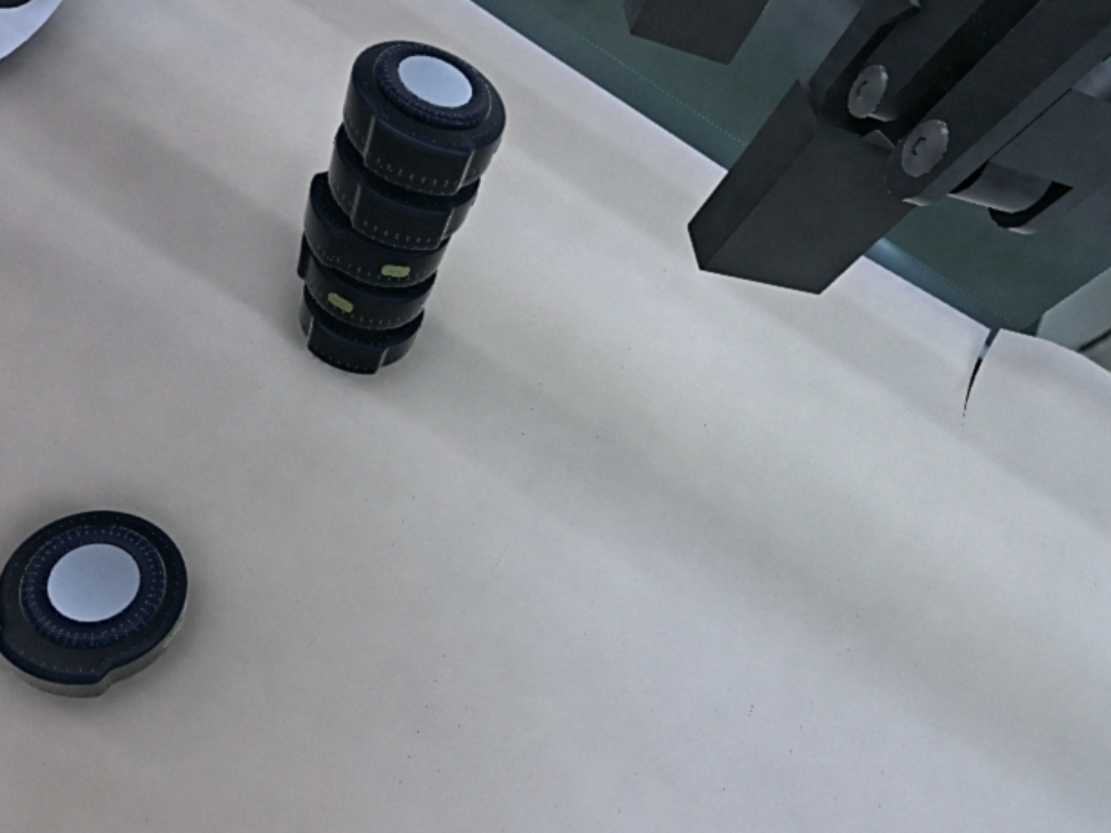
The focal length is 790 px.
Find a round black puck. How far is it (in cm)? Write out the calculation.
Location: (123, 592)
Edges: (90, 510), (90, 697)
Apparent size = 697 - 510 = 187 px
Real size ≈ 3.2 cm
Depth = focal length × real size / apparent size = 790 × 3.2 / 187 = 13.5 cm
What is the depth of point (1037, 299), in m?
0.35
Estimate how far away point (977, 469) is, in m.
0.26
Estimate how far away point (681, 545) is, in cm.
19.7
